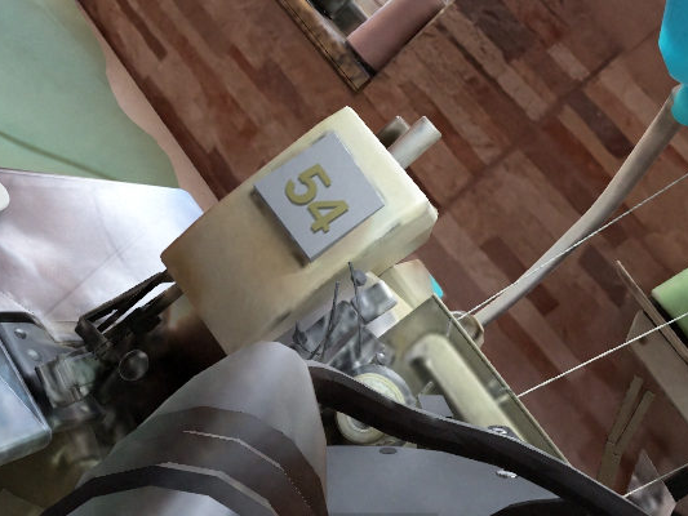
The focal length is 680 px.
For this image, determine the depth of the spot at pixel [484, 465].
Roughly 13.1 cm.
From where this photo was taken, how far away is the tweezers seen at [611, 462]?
Somewhere near 48.9 cm.
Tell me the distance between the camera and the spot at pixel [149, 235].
I'd say 36.3 cm.
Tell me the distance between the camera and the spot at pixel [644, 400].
Around 48.1 cm.
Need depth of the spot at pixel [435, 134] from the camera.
Close to 26.1 cm.
